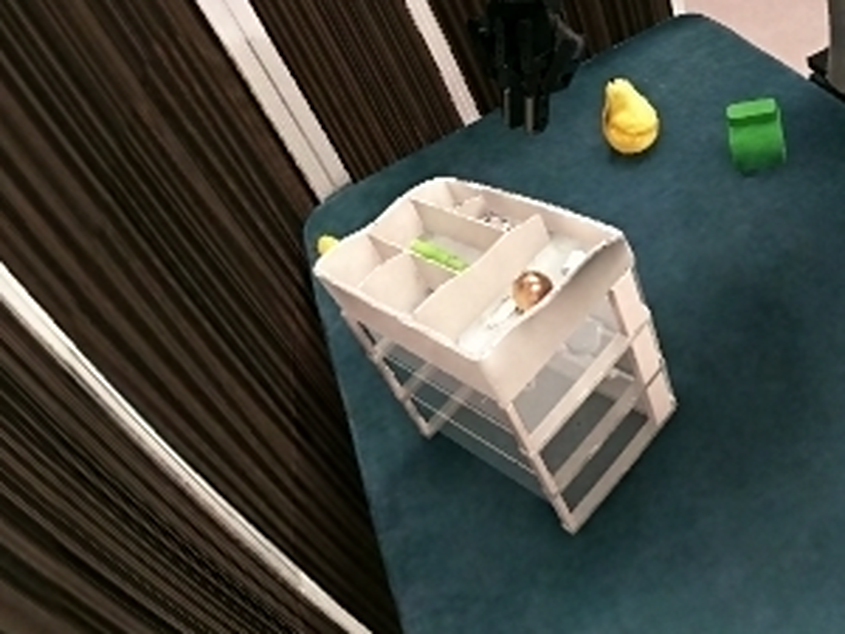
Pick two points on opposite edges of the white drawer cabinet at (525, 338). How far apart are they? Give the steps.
Actual size ≈ 31.7 cm
Endpoints: (420, 186), (622, 478)
Size in pixels = √((622 − 420)² + (478 − 186)²) = 355 px
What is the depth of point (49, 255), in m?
0.805
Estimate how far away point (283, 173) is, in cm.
119.0
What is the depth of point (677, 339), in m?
0.741
